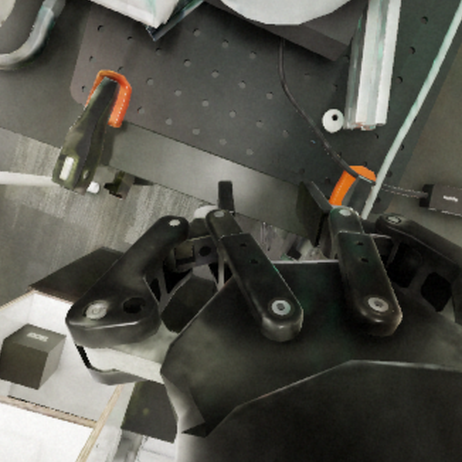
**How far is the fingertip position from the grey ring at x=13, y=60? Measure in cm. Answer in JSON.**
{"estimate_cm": 25.2}

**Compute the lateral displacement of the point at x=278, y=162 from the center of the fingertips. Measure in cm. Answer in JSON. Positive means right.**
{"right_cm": 3.0}

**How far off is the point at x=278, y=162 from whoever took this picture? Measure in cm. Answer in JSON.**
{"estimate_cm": 25.6}

